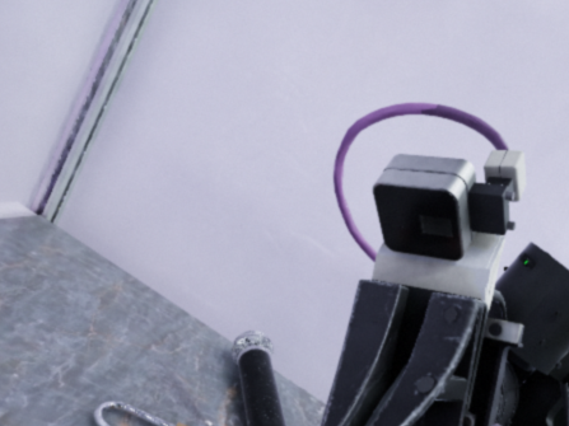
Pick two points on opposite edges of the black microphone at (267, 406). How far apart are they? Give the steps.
Actual span ~ 3.8 cm
Opposite edges: (245, 411), (281, 404)
Apparent span = sqrt((281 - 245)**2 + (411 - 404)**2) = 37 px
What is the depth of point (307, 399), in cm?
79.5
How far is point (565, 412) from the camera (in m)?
0.35
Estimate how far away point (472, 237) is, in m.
0.29
